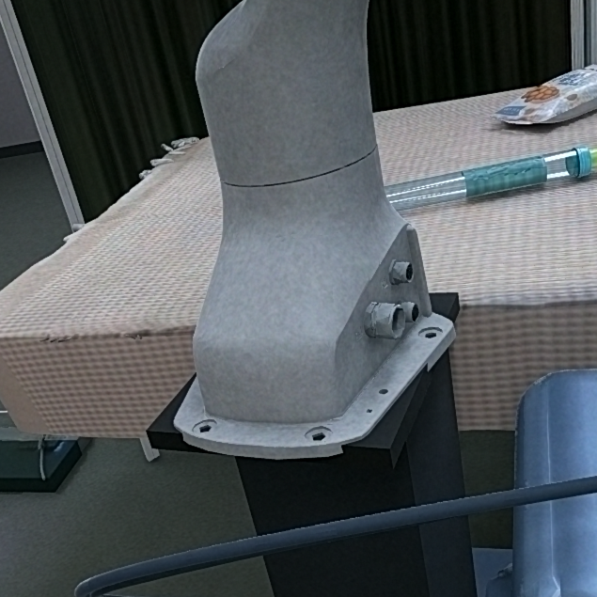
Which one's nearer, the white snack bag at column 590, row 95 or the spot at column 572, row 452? spot at column 572, row 452
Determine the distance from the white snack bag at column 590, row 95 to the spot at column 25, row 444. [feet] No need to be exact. 5
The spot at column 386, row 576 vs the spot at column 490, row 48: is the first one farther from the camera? nope
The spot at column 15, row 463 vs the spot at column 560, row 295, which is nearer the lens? spot at column 560, row 295
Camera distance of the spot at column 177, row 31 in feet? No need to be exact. 5
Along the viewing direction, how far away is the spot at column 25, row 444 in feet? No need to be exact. 6
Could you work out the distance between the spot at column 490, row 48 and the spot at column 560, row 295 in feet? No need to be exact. 4
